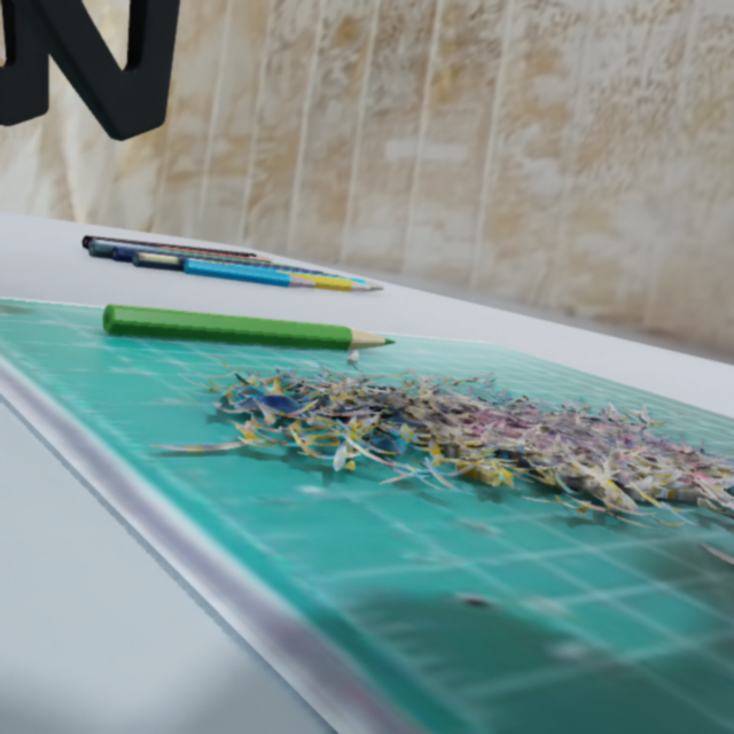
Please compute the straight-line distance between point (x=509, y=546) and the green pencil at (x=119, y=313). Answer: 5.4 inches
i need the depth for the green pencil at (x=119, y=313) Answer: 8.9 inches
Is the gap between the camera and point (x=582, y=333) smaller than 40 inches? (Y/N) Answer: Y
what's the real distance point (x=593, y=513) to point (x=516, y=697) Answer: 2.7 inches
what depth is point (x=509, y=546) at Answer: 4.8 inches
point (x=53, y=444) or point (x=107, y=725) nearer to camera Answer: point (x=107, y=725)
